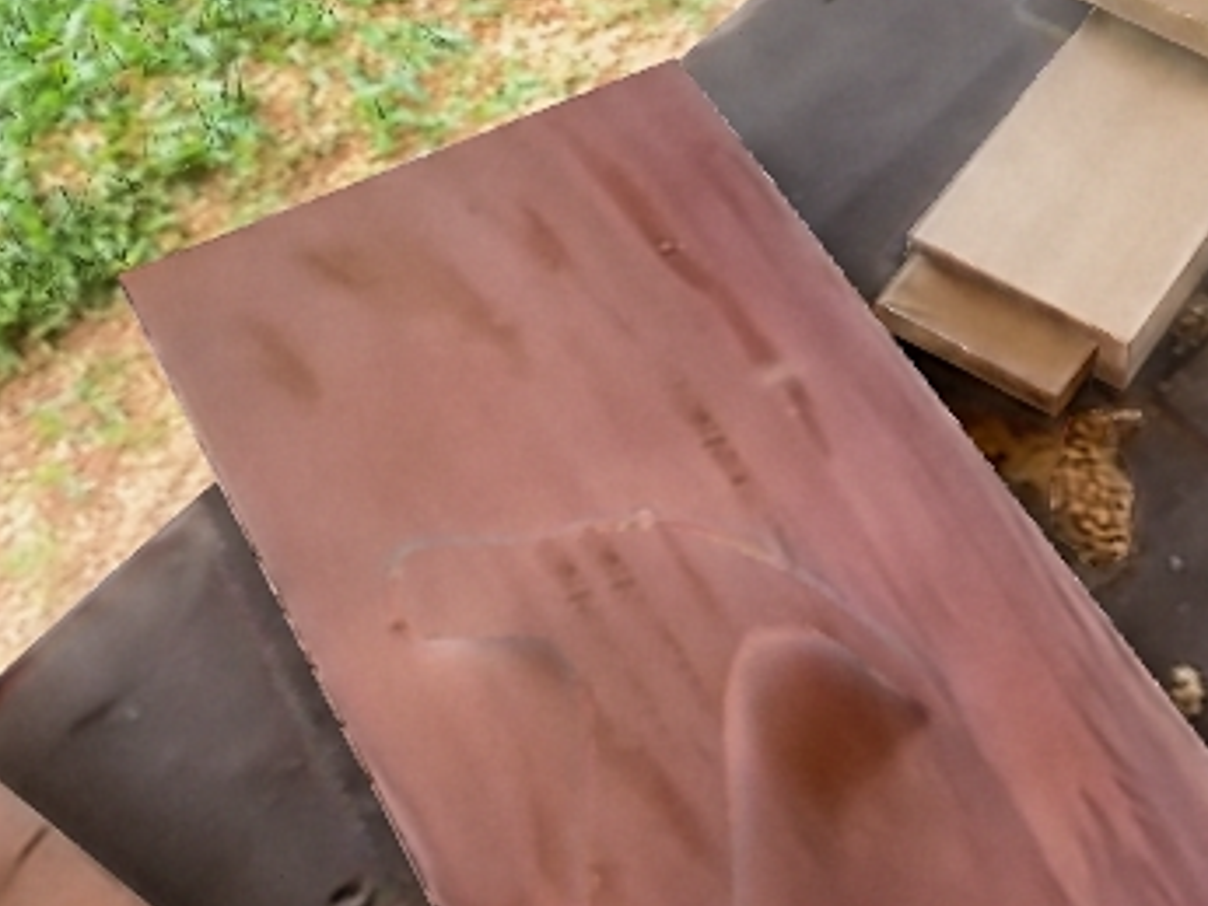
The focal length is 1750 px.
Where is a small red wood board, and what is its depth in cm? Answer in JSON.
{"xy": [516, 404], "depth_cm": 49.6}
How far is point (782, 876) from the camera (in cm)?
42.6
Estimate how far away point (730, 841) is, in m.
0.430
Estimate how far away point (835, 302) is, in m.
0.518
